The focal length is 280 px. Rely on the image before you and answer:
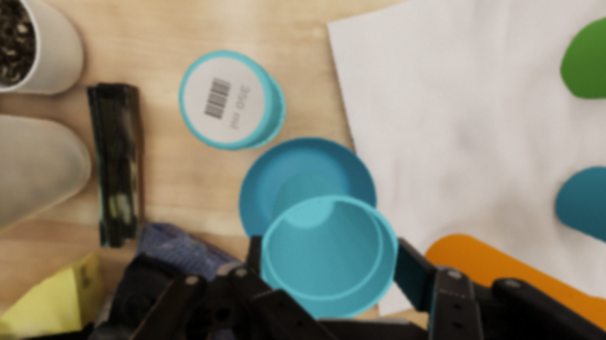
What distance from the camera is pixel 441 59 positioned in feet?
0.901

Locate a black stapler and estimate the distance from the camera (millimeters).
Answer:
[123, 204], 246 millimeters

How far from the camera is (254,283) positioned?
3.87 inches

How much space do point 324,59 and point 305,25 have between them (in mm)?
33

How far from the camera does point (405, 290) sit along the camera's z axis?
138 millimetres

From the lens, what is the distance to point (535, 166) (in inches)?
11.43

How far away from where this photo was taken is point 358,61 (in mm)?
265

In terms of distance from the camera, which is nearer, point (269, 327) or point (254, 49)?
point (269, 327)

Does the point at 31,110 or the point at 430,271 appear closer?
the point at 430,271

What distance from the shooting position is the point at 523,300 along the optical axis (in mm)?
103

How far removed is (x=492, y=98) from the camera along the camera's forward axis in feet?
0.890

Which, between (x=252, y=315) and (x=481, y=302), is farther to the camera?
(x=481, y=302)

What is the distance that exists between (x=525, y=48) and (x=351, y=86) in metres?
0.149

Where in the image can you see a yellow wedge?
[58,299]

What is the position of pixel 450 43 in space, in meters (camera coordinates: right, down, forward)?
(0.123, -0.107, 0.274)

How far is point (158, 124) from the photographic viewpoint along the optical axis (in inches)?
10.29

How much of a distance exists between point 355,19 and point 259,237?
0.689ft

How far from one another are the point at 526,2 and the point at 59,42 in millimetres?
387

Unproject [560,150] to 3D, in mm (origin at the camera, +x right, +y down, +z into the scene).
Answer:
(237, -15, 298)
